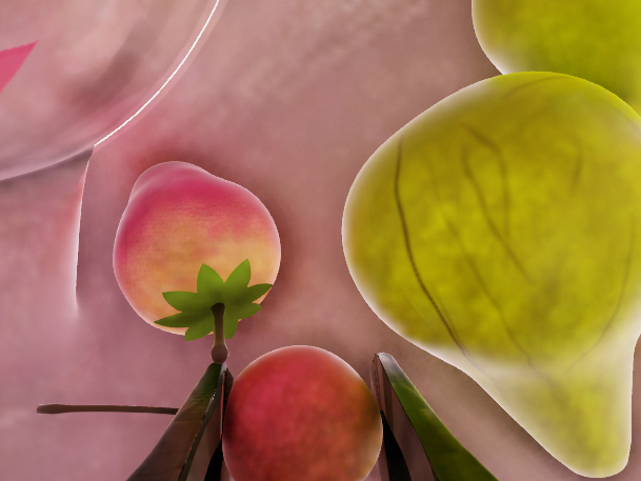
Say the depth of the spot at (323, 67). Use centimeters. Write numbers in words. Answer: fourteen centimetres
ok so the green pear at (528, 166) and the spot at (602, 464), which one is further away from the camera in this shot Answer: the spot at (602, 464)
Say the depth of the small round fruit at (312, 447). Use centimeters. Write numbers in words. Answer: seven centimetres
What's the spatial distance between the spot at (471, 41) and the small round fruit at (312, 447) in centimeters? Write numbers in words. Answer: thirteen centimetres
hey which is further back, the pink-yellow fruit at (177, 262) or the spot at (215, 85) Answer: the spot at (215, 85)
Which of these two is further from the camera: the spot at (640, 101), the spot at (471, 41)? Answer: the spot at (471, 41)
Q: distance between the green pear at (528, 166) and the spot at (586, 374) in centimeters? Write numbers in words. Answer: four centimetres
